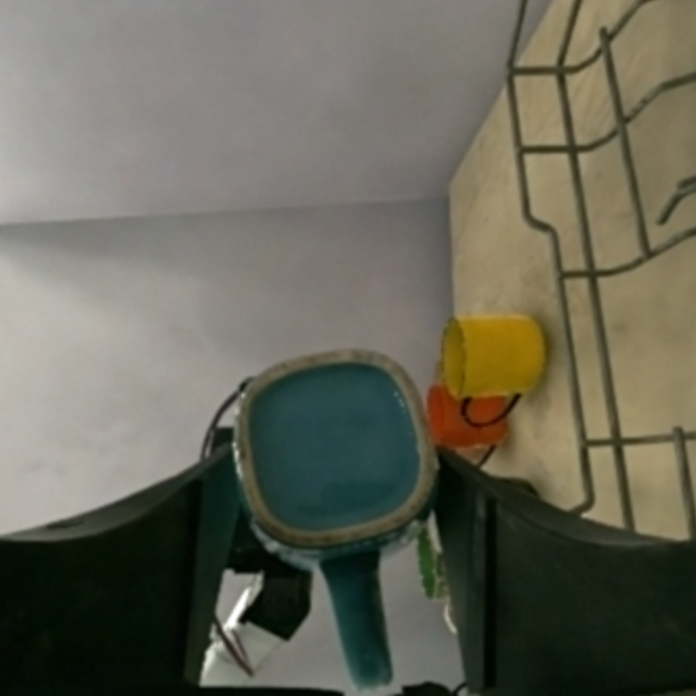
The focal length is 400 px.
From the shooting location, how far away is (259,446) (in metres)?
0.100

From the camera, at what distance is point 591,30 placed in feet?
1.204

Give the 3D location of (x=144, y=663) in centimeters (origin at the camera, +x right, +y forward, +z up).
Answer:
(-4.1, 6.9, -6.6)

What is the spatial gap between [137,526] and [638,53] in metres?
0.407

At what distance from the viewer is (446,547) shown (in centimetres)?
11.3

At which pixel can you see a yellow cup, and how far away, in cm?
(518, 348), 40.5 cm

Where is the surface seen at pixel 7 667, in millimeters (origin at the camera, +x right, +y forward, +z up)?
(-40, 40, -39)

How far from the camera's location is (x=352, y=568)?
97 millimetres

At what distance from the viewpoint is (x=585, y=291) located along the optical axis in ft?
1.160

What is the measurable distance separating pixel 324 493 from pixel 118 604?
0.048 m

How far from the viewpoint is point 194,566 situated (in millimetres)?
89

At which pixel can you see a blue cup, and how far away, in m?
(299, 419), 0.104 m

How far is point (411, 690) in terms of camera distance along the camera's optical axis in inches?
16.64

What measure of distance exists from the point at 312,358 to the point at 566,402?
34.6cm

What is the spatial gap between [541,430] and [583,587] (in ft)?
1.330

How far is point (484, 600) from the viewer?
8.3cm
